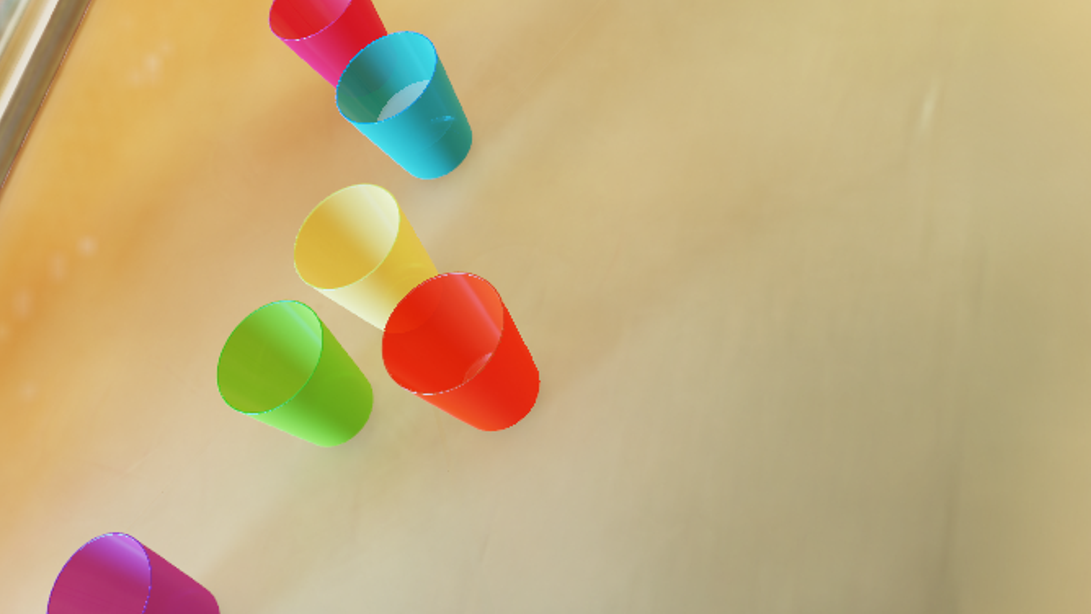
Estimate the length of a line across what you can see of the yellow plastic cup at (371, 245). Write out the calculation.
Physical size: about 7.1 cm
Edge pixels: (323, 294), (403, 214)
Size in the image = sqrt((403 - 323)^2 + (294 - 214)^2) = 113 px
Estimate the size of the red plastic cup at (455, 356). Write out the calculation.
Physical size: about 10.0 cm
Edge pixels: (418, 285), (494, 430)
Size in the image = sqrt((494 - 418)^2 + (430 - 285)^2) = 164 px
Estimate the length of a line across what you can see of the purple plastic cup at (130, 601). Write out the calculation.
Physical size: about 10.1 cm
Edge pixels: (50, 593), (218, 610)
Size in the image = sqrt((218 - 50)^2 + (610 - 593)^2) = 169 px
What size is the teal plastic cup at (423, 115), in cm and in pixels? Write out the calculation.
Physical size: about 10.4 cm
Edge pixels: (359, 51), (465, 157)
Size in the image = sqrt((465 - 359)^2 + (157 - 51)^2) = 150 px
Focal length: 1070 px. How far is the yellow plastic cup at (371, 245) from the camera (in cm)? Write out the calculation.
Depth = focal length * physical size / size in the image = 1070 * 7.1 / 113 = 67.2 cm
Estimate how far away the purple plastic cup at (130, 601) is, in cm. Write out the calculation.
Depth = focal length * physical size / size in the image = 1070 * 10.1 / 169 = 63.9 cm
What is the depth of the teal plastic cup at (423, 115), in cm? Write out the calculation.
Depth = focal length * physical size / size in the image = 1070 * 10.4 / 150 = 74.2 cm
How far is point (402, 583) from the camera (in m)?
0.644
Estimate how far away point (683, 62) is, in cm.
72.9
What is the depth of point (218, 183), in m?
0.885
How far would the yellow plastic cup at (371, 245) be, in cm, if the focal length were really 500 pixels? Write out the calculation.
Depth = focal length * physical size / size in the image = 500 * 7.1 / 113 = 31.4 cm
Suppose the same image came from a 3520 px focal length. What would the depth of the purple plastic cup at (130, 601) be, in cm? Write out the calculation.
Depth = focal length * physical size / size in the image = 3520 * 10.1 / 169 = 210.4 cm
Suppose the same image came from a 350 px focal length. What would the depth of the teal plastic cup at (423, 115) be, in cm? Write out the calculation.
Depth = focal length * physical size / size in the image = 350 * 10.4 / 150 = 24.3 cm
